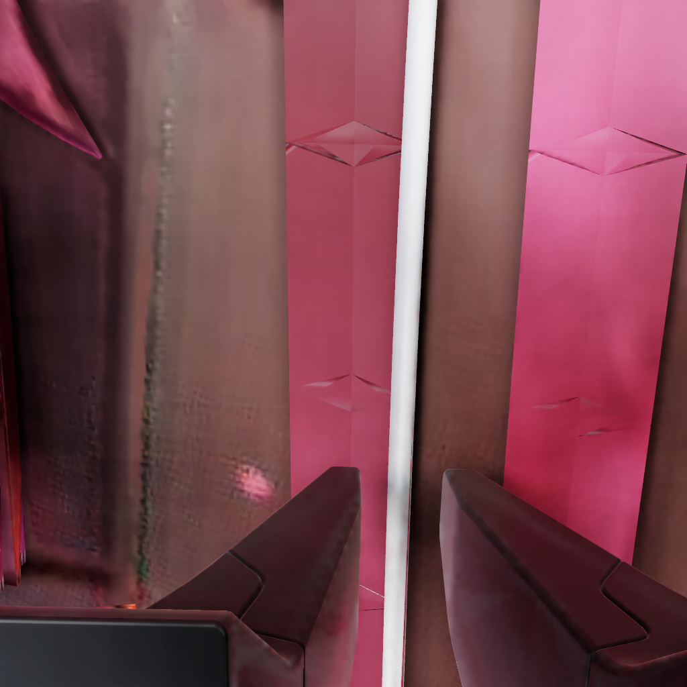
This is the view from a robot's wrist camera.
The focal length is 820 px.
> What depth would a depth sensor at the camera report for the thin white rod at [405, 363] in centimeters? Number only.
11.4
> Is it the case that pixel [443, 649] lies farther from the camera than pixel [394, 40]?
Yes.
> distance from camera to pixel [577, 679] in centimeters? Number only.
6.2
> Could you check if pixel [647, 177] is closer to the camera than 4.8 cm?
No.
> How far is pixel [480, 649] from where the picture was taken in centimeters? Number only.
8.7
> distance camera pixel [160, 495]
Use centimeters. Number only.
13.7
